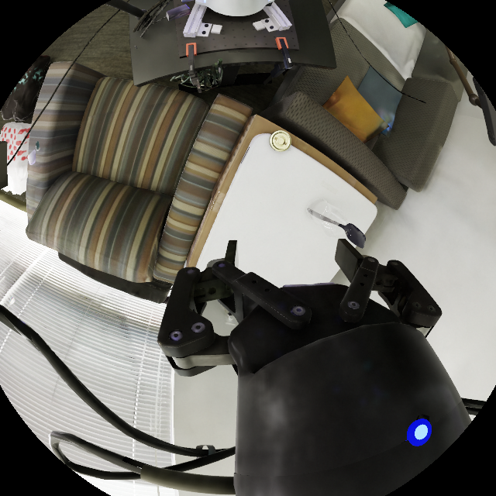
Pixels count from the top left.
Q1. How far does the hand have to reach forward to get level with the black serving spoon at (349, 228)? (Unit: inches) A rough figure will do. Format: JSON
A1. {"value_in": 13}

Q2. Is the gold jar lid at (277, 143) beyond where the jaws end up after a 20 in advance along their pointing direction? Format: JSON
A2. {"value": false}

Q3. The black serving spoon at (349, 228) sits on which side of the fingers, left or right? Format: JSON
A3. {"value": "right"}

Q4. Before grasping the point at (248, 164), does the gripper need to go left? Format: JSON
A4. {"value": true}

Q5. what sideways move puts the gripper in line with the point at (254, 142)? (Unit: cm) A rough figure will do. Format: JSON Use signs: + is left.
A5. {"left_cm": 2}

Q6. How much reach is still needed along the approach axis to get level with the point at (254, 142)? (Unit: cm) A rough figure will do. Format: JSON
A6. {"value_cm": 43}

